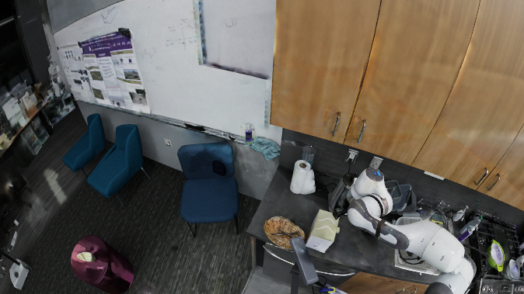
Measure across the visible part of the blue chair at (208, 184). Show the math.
Real size ≈ 64.2 cm
Endpoints: (206, 143), (210, 222)
Apparent size = √((210 - 206)² + (222 - 143)²) = 79 px
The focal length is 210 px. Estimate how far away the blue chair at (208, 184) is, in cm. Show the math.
Depth = focal length · real size / apparent size = 210 · 64.2 / 79 = 170.7 cm
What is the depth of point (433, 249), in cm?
40.6
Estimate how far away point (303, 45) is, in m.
0.667
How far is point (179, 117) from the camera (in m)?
1.856
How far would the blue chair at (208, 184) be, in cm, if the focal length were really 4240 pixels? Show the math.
Depth = focal length · real size / apparent size = 4240 · 64.2 / 79 = 3445.7 cm
